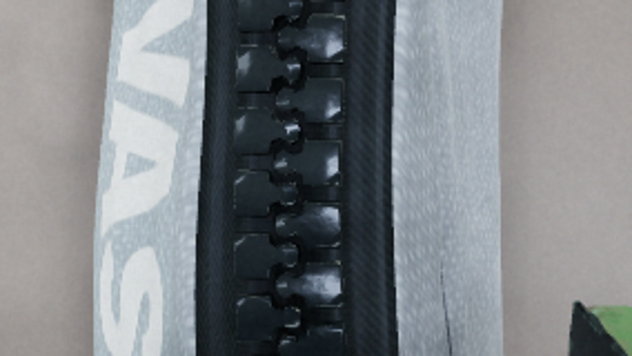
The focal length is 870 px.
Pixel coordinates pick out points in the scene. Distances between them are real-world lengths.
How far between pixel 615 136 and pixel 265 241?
12.2cm

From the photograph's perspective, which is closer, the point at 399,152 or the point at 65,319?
the point at 399,152

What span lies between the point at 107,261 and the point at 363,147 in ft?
0.231

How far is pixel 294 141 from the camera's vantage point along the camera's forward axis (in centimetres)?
11.4

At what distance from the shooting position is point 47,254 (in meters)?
0.203

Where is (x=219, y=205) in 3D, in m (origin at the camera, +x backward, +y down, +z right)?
(-0.118, 0.004, -0.013)

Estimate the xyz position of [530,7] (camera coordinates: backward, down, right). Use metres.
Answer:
(-0.208, -0.040, 0.050)

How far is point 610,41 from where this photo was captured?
20.8cm

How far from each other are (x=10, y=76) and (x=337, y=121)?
118 mm

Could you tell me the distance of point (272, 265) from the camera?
0.115m

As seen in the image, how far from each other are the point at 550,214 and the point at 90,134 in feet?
0.360

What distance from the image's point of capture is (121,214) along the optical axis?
0.526 feet

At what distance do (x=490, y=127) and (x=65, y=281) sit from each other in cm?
10.4

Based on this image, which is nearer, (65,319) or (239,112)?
(239,112)

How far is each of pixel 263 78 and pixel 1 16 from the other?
114 mm

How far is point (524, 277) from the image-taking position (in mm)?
207

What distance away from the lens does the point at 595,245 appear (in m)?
0.207

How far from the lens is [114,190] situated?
0.539ft

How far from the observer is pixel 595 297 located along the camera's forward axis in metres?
0.207

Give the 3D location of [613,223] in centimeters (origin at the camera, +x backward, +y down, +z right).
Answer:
(-20.7, 1.1, 6.9)
